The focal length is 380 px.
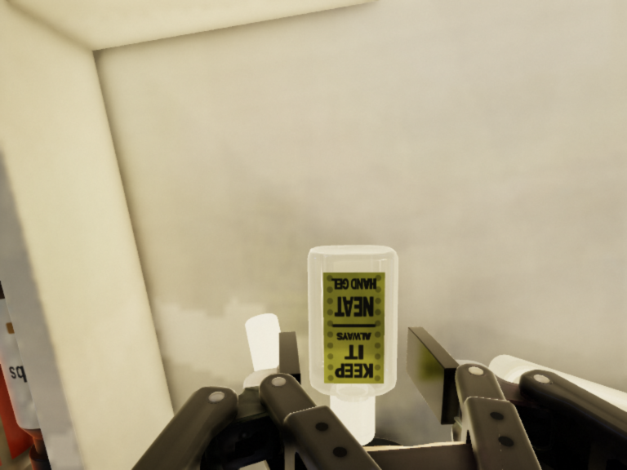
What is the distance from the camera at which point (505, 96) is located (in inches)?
7.44

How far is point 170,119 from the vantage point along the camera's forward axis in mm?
195

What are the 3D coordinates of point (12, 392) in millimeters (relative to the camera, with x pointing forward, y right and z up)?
(169, -133, -70)

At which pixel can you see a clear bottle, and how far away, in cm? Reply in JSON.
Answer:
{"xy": [350, 290], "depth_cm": 17.2}

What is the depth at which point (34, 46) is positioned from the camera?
150 millimetres

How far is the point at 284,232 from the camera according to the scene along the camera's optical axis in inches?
7.91

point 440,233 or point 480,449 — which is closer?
point 480,449

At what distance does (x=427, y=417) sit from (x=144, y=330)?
160 mm

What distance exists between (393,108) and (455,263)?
0.086m

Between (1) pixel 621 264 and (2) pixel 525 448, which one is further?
(1) pixel 621 264

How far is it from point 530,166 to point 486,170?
0.022 metres

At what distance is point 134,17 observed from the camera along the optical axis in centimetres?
16.4

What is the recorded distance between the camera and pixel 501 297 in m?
0.203

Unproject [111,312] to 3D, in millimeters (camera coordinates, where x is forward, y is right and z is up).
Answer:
(172, -91, -35)

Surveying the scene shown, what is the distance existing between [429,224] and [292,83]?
0.327 ft

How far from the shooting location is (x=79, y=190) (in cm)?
16.3

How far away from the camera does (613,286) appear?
0.657 ft

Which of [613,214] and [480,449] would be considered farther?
[613,214]
